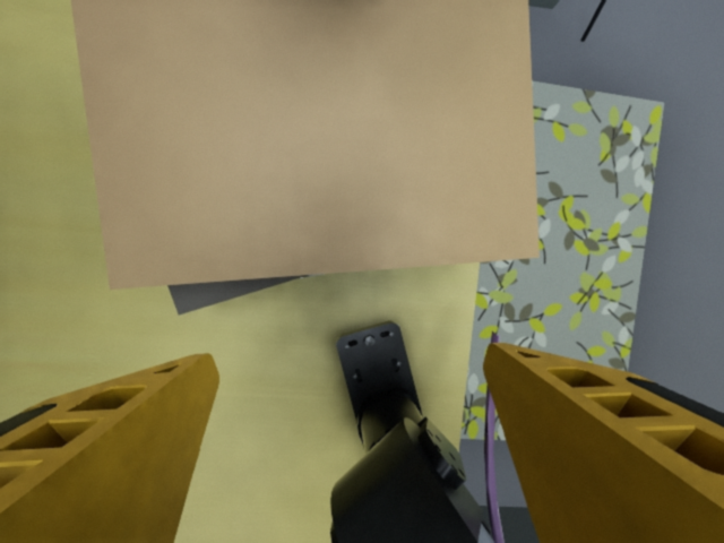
Point (415, 110) lies at roughly 0.157 m from the camera.
The camera sees point (230, 156) at a depth of 0.149 m.
distance from point (164, 132) to point (149, 69) is roughly 0.035 m
The estimated depth of point (351, 166) from the camera is 0.155 m.
The distance between the camera and point (457, 17) comes out to 0.156 m.
